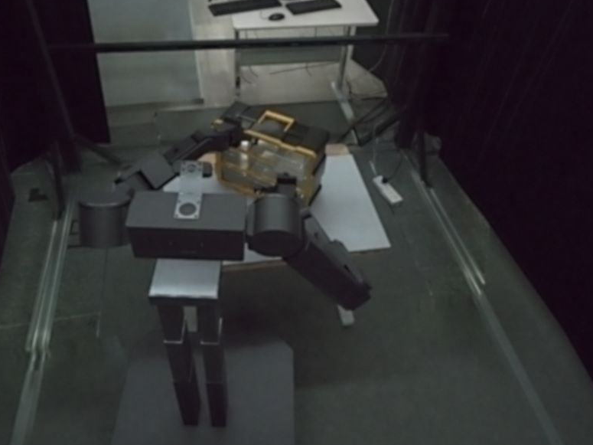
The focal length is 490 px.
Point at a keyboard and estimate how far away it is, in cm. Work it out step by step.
Location: (332, 3)
Edges: (287, 9), (338, 1)
Apparent size = √((338 - 287)² + (9 - 1)²) = 52 px
Actual size ≈ 31.9 cm
Distance from the camera = focal length · actual size / apparent size = 490 · 31.9 / 52 = 300.6 cm
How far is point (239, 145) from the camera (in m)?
1.661
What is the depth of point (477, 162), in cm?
250.1
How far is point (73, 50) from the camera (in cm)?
236.8
